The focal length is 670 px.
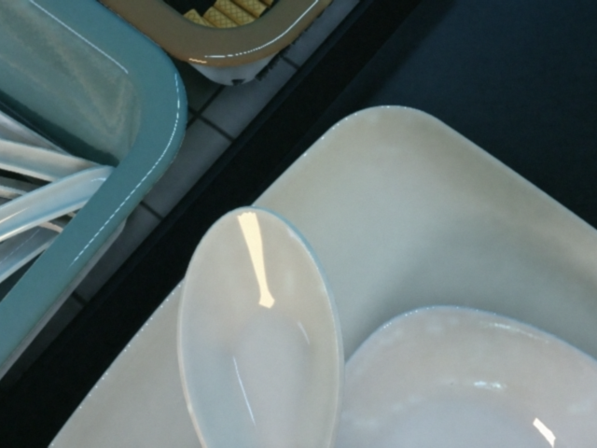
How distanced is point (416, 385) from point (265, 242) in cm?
12.2

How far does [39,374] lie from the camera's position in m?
0.257

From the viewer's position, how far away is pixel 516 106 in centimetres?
30.9

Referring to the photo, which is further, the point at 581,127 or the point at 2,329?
the point at 581,127

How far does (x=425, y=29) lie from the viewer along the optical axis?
0.317 meters

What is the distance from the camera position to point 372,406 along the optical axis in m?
0.250

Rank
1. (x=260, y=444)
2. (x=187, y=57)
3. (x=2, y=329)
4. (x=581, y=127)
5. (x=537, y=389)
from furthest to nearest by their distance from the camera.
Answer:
(x=581, y=127) > (x=537, y=389) > (x=187, y=57) > (x=2, y=329) > (x=260, y=444)

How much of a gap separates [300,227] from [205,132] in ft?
0.219

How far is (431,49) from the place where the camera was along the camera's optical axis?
0.315m

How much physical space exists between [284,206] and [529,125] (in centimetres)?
12.1

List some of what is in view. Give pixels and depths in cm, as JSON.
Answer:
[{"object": "brown bin", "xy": [239, 55], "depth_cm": 21.4}, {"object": "white spoon", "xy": [259, 341], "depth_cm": 16.7}]

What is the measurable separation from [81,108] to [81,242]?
0.259ft

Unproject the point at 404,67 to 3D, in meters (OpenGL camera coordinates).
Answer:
(0.049, 0.072, -0.312)

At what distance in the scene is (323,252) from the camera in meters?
0.278

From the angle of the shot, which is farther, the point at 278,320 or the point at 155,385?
the point at 155,385

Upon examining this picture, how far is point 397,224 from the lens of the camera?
0.926 feet

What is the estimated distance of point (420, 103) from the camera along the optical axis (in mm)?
307

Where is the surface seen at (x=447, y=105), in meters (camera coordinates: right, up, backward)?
(0.068, 0.054, -0.308)
